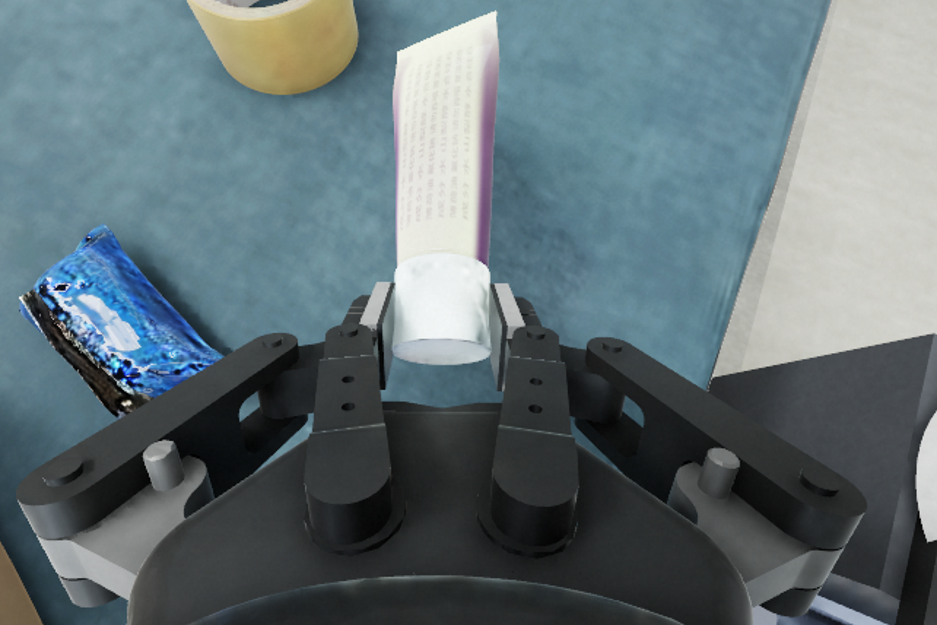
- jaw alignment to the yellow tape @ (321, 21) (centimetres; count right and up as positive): [-7, 11]
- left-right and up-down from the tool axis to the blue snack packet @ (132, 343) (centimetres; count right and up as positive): [-14, -3]
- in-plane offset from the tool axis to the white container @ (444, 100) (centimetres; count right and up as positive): [0, 7]
